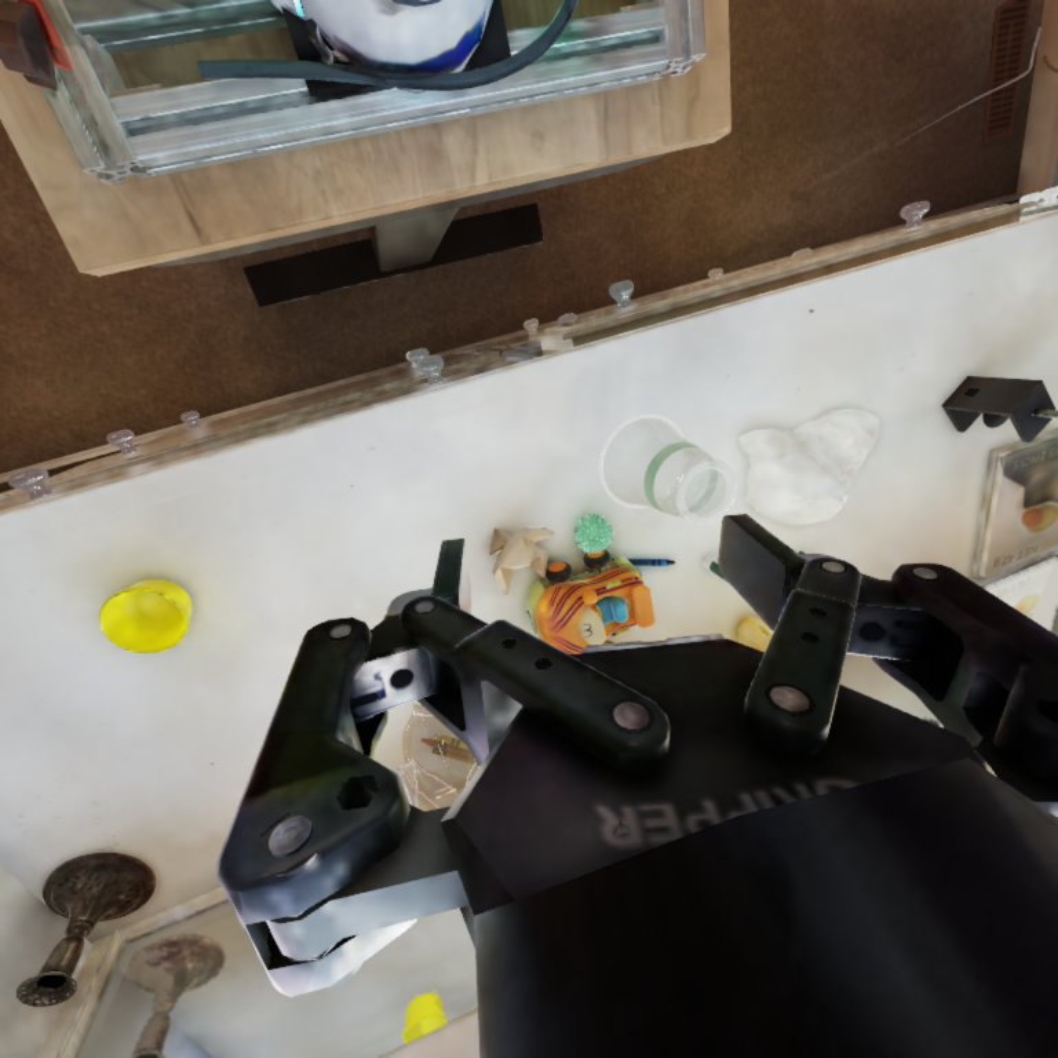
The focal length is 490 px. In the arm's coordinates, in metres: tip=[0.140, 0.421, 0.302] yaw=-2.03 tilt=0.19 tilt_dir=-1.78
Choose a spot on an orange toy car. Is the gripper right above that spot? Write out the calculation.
Orange toy car: at (577, 620)
Spot straight below the gripper: (470, 420)
Error right in the image: about 0.073 m
Error up in the image: about -0.189 m
Image right, in the arm's axes = (cos(yaw), sin(yaw)) = (cos(-2.03), sin(-2.03)) = (-0.443, -0.896)
Image up, in the arm's axes = (-sin(yaw), cos(yaw)) = (0.896, -0.443)
Move = error right * image right + error up * image up = 0.073 * (-0.443, -0.896) + (-0.189) * (0.896, -0.443) = (-0.202, 0.018) m
Target = tip + move = (0.140, 0.421) + (-0.202, 0.018) = (-0.062, 0.439) m
Length of the move = sqrt((-0.202)^2 + 0.018^2) = 0.203 m
Lined up (within 0.02 m)? 0.203 >= 0.02, so no
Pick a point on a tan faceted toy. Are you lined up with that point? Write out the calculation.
Tan faceted toy: at (503, 573)
Spot straight below the gripper: (470, 420)
Error right in the image: about 0.009 m
Error up in the image: about -0.135 m
Image right, in the arm's axes = (cos(yaw), sin(yaw)) = (cos(-2.03), sin(-2.03)) = (-0.443, -0.896)
Image up, in the arm's axes = (-sin(yaw), cos(yaw)) = (0.896, -0.443)
Move = error right * image right + error up * image up = 0.009 * (-0.443, -0.896) + (-0.135) * (0.896, -0.443) = (-0.125, 0.052) m
Target = tip + move = (0.140, 0.421) + (-0.125, 0.052) = (0.015, 0.473) m
Length of the move = sqrt((-0.125)^2 + 0.052^2) = 0.135 m
Lined up (within 0.02 m)? 0.135 >= 0.02, so no
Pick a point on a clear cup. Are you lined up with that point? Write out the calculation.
Clear cup: at (653, 445)
Spot straight below the gripper: (470, 420)
Error right in the image: about 0.152 m
Error up in the image: about -0.031 m
Image right, in the arm's axes = (cos(yaw), sin(yaw)) = (cos(-2.03), sin(-2.03)) = (-0.443, -0.896)
Image up, in the arm's axes = (-sin(yaw), cos(yaw)) = (0.896, -0.443)
Move = error right * image right + error up * image up = 0.152 * (-0.443, -0.896) + (-0.031) * (0.896, -0.443) = (-0.095, -0.122) m
Target = tip + move = (0.140, 0.421) + (-0.095, -0.122) = (0.045, 0.299) m
Length of the move = sqrt((-0.095)^2 + (-0.122)^2) = 0.155 m
Lined up (within 0.02 m)? 0.155 >= 0.02, so no
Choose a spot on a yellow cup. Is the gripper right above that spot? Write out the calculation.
Yellow cup: at (135, 620)
Spot straight below the gripper: (470, 420)
Error right in the image: about -0.301 m
Error up in the image: about -0.133 m
Image right, in the arm's axes = (cos(yaw), sin(yaw)) = (cos(-2.03), sin(-2.03)) = (-0.443, -0.896)
Image up, in the arm's axes = (-sin(yaw), cos(yaw)) = (0.896, -0.443)
Move = error right * image right + error up * image up = -0.301 * (-0.443, -0.896) + (-0.133) * (0.896, -0.443) = (0.014, 0.329) m
Target = tip + move = (0.140, 0.421) + (0.014, 0.329) = (0.154, 0.750) m
Length of the move = sqrt(0.014^2 + 0.329^2) = 0.329 m
Lined up (within 0.02 m)? 0.329 >= 0.02, so no
